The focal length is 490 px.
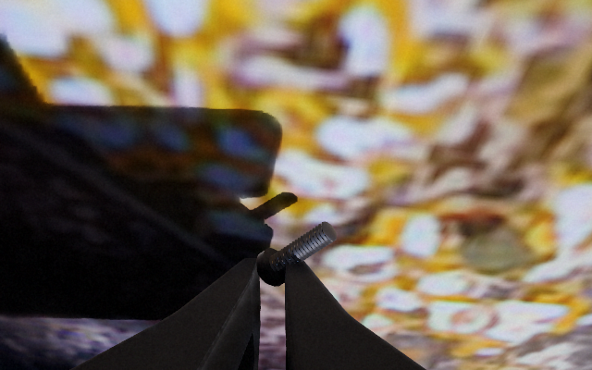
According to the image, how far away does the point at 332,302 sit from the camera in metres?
0.064

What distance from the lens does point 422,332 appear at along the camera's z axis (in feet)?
0.433

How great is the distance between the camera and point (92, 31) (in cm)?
7.1

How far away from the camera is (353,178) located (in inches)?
3.54

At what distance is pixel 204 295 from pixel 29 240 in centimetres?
6.3

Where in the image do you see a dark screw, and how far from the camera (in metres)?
(267,266), 0.087 metres

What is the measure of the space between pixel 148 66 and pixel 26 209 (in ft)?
0.159

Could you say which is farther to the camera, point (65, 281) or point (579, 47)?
point (65, 281)

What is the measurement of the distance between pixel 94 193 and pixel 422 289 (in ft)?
0.250

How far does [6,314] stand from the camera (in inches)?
5.32

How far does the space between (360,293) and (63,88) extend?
7.9 centimetres

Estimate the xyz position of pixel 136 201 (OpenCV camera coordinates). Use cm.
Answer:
(-3.2, 0.3, 9.8)

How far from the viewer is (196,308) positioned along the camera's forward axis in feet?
0.202

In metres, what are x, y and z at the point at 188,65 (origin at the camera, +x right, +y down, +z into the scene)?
(-0.016, -0.018, 0.074)

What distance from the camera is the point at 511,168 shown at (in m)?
0.086

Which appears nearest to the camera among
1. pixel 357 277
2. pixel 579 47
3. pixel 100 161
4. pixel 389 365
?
pixel 389 365

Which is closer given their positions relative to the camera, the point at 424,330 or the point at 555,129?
the point at 555,129

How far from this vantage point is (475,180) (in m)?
0.089
